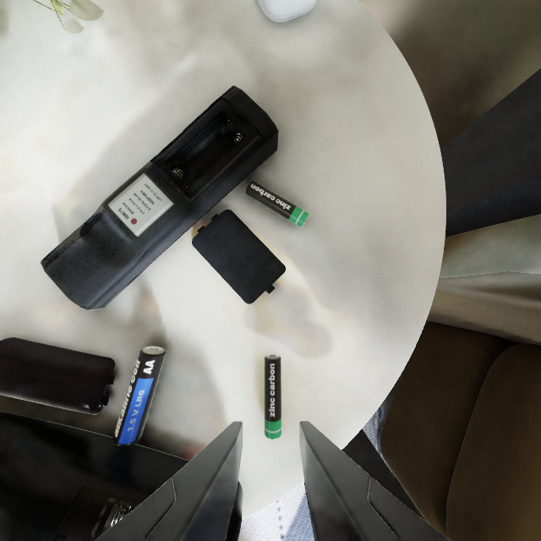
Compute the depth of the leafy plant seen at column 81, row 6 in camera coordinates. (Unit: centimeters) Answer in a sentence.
The estimated depth of the leafy plant seen at column 81, row 6 from the camera is 11.9 cm.
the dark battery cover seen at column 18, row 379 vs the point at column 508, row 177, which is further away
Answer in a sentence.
Ranking the dark battery cover seen at column 18, row 379 and the point at column 508, row 177 by depth, the farther comes out as the point at column 508, row 177.
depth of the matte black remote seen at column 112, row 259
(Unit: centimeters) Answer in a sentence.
The estimated depth of the matte black remote seen at column 112, row 259 from the camera is 10.7 cm.
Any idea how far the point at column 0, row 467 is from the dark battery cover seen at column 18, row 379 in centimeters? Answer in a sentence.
The distance from the point at column 0, row 467 to the dark battery cover seen at column 18, row 379 is 4.0 cm.
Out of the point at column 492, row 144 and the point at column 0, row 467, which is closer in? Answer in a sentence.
Comparing the point at column 492, row 144 and the point at column 0, row 467, the smaller distance from the camera belongs to the point at column 0, row 467.
